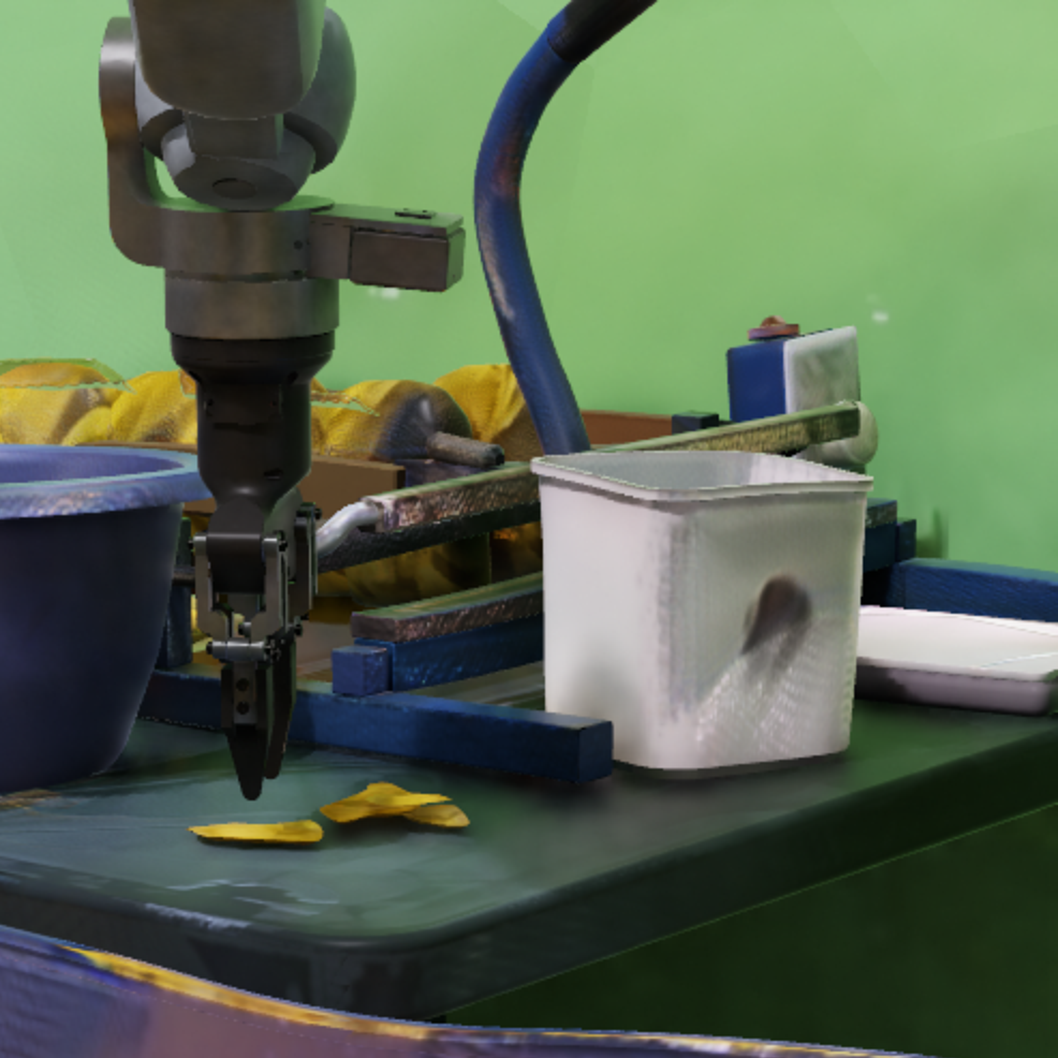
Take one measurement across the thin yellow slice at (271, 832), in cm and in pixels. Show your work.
True size ≈ 5.4 cm
Opposite edges: (197, 832), (321, 832)
Size in the image = 321 - 197 = 124 px
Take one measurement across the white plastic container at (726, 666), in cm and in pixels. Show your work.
True size ≈ 14.7 cm
Opposite edges: (545, 614), (860, 614)
Size in the image = 860 - 545 = 315 px
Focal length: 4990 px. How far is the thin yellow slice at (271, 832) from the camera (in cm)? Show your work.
Depth = focal length · true size / size in the image = 4990 · 5.4 / 124 = 217.3 cm
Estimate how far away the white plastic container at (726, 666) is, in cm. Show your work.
Depth = focal length · true size / size in the image = 4990 · 14.7 / 315 = 232.9 cm
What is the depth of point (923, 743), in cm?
235.3
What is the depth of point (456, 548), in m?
2.60
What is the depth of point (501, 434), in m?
2.66
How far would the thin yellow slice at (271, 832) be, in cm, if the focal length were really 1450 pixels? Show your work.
Depth = focal length · true size / size in the image = 1450 · 5.4 / 124 = 63.1 cm
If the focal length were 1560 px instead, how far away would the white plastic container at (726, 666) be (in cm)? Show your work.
Depth = focal length · true size / size in the image = 1560 · 14.7 / 315 = 72.8 cm
